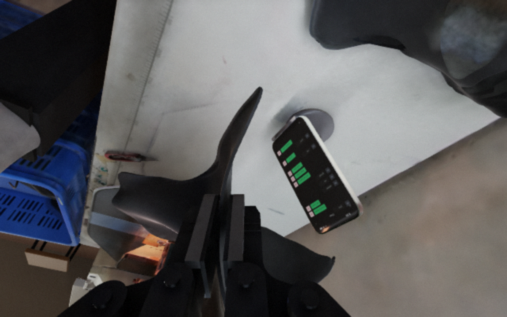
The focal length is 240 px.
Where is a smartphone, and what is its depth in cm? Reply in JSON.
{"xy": [338, 206], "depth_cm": 31.2}
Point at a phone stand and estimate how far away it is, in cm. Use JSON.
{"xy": [323, 120], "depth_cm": 39.3}
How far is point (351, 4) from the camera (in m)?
0.255
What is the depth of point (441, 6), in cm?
21.8
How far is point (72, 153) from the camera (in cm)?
67.5
